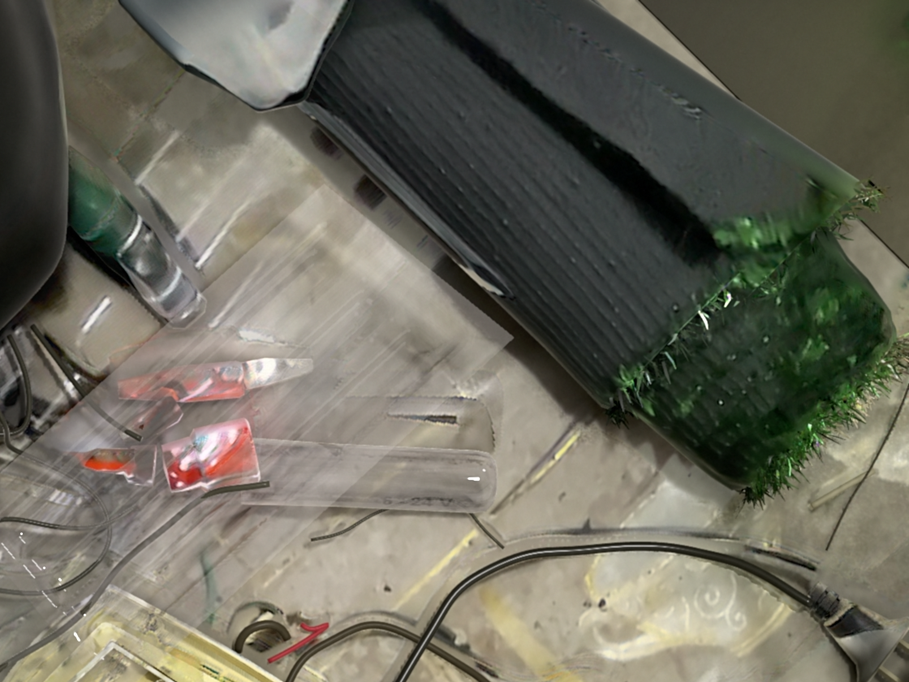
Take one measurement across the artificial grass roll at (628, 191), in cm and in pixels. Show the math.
True size ~ 11.3 cm
Edges: (533, 336), (704, 76)
Size in pixels = sqrt((704 - 533)**2 + (336 - 76)**2) = 311 px
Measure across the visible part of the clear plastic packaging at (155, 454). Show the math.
True size ~ 9.0 cm
Edges: (93, 388), (262, 567)
Size in pixels = sqrt((262 - 93)**2 + (567 - 388)**2) = 246 px
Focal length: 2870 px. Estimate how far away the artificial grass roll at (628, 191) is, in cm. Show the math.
Depth = focal length * true size / size in pixels = 2870 * 11.3 / 311 = 104.3 cm
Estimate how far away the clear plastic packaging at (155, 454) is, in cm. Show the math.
Depth = focal length * true size / size in pixels = 2870 * 9.0 / 246 = 105.0 cm
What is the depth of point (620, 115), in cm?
102.7
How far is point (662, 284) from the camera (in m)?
1.02
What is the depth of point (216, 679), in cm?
105.8
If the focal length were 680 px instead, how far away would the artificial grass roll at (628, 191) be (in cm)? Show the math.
Depth = focal length * true size / size in pixels = 680 * 11.3 / 311 = 24.7 cm
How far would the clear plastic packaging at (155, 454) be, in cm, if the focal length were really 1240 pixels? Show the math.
Depth = focal length * true size / size in pixels = 1240 * 9.0 / 246 = 45.4 cm
